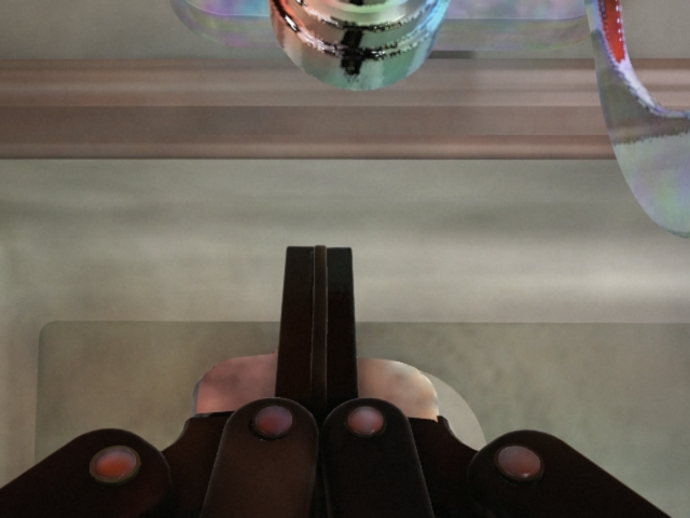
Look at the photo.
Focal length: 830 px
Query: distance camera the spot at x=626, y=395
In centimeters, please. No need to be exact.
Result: 39 centimeters.
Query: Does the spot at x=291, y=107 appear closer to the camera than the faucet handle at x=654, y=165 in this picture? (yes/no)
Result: No.
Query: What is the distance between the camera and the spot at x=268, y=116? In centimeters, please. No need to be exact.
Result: 28 centimeters.
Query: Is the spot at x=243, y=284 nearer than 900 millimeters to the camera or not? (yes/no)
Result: Yes.
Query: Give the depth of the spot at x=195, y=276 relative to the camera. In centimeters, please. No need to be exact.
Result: 39 centimeters.
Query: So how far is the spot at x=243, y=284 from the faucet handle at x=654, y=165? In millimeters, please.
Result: 228 millimeters.
